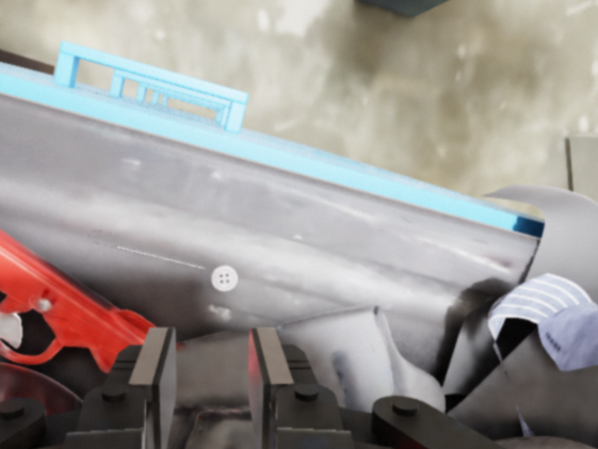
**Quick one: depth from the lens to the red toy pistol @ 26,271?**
0.21 m

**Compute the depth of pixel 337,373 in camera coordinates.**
0.24 m

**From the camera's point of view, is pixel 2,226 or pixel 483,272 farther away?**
Pixel 483,272

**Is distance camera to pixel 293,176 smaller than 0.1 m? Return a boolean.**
False

